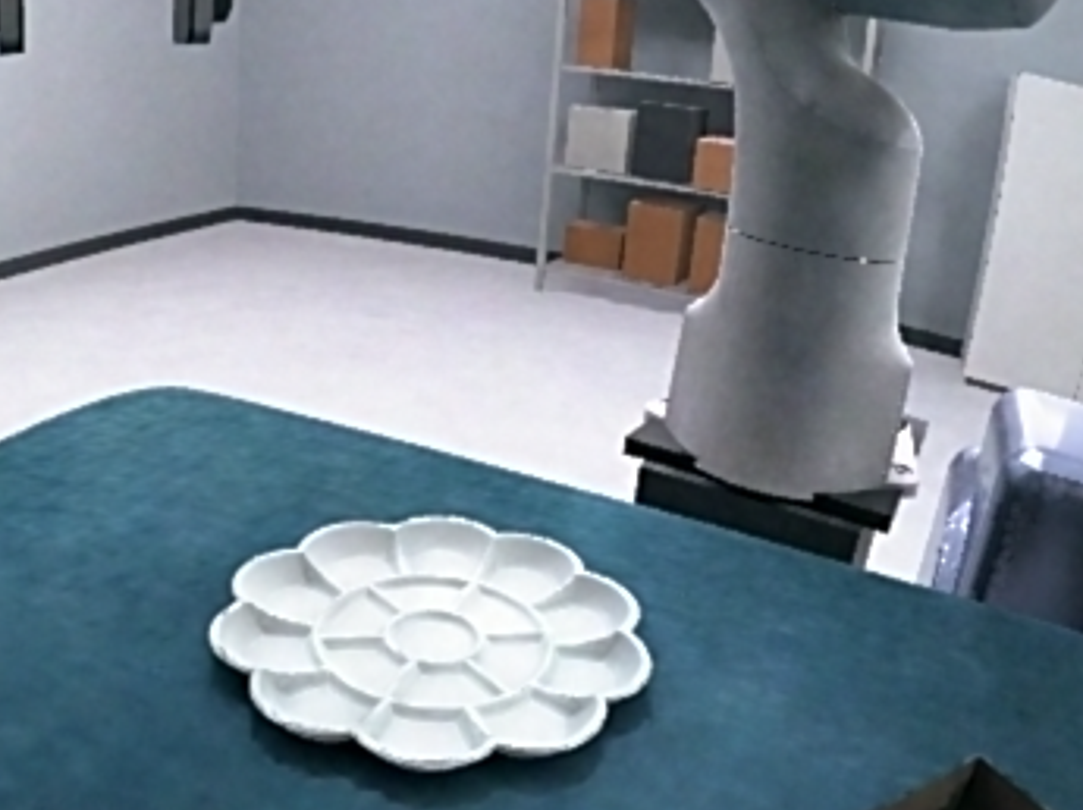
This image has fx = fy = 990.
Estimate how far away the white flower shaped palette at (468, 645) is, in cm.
39.4
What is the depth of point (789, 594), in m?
0.457
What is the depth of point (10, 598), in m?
0.415
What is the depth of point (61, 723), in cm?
34.3
